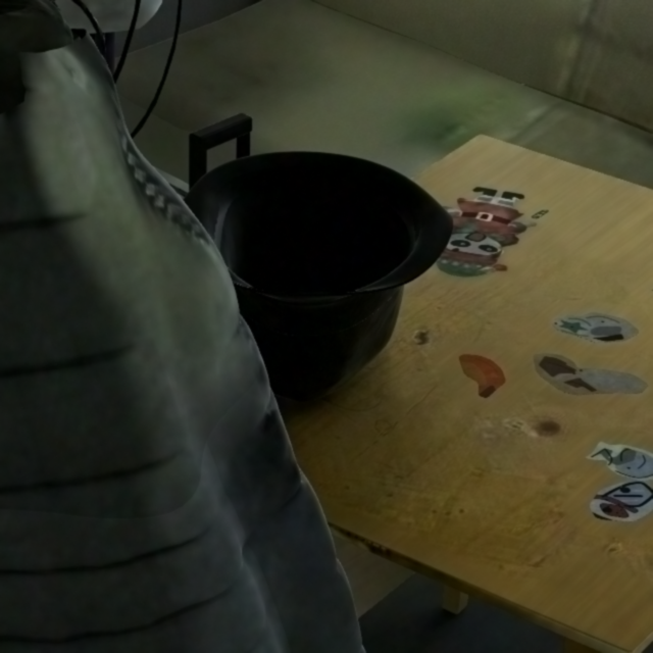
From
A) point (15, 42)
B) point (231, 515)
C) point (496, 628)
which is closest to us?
point (15, 42)

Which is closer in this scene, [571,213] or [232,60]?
[571,213]

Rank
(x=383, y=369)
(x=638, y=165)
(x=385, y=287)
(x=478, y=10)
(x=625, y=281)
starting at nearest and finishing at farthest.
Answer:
(x=385, y=287)
(x=383, y=369)
(x=625, y=281)
(x=638, y=165)
(x=478, y=10)

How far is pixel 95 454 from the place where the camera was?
1.344 metres

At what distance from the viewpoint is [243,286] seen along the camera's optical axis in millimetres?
1705

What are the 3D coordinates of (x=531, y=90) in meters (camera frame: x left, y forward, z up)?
(-0.308, 3.560, 0.356)

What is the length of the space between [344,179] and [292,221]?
5.6 cm

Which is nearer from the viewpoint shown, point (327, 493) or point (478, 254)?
point (327, 493)

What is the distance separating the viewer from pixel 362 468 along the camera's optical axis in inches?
69.10

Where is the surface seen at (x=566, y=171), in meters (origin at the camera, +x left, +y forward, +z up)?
(-0.221, 2.176, 0.142)

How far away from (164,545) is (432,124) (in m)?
2.123

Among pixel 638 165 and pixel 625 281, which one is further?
pixel 638 165

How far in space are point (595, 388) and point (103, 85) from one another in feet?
2.105

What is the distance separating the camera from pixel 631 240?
206.7 cm

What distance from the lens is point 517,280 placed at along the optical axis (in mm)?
2002

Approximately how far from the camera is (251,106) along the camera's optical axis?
3517 mm

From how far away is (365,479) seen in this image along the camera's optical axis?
1744mm

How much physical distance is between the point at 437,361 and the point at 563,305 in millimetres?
143

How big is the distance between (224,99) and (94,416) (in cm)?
223.8

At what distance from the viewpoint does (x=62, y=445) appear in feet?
4.371

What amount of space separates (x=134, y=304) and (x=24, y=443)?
10.0 centimetres

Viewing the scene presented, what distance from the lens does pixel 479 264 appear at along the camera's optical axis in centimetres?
202.3

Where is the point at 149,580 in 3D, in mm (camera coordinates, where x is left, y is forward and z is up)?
(104, 1388, -149)
